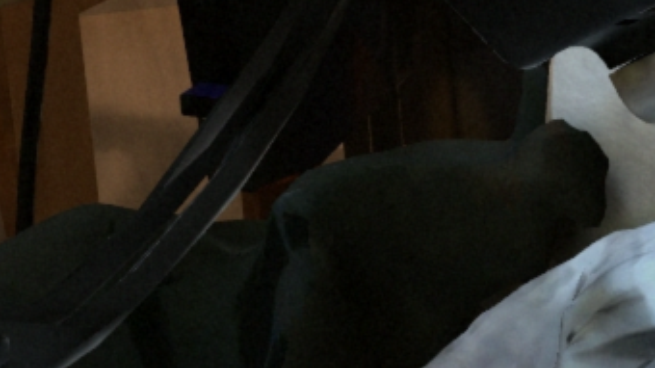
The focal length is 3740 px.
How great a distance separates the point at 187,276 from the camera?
0.785m

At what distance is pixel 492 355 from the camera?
25.96 inches

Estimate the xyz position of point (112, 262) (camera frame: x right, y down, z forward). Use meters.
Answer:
(-0.035, 0.013, 0.612)

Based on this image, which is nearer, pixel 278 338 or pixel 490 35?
pixel 490 35

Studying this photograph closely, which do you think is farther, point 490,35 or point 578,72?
point 578,72

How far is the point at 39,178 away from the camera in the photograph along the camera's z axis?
2183mm

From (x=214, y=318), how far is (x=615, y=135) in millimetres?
93

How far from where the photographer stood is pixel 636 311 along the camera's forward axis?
2.025 ft

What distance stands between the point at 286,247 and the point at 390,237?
2.3 cm

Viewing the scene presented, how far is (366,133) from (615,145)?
390 millimetres

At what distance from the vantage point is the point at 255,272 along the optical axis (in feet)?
2.548

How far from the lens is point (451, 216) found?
2.502 feet

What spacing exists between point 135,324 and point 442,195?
0.070 m

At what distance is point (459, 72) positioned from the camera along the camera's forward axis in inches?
43.15

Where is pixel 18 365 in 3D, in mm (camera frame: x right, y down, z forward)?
(-48, 28, 577)

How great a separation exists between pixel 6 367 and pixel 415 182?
20.5 centimetres

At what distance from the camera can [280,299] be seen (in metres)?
0.759

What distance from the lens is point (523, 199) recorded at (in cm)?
75.3

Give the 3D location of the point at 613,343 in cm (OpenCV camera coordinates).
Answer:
(4.7, 2.6, 61.2)

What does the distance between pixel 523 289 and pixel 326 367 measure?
3.81 inches
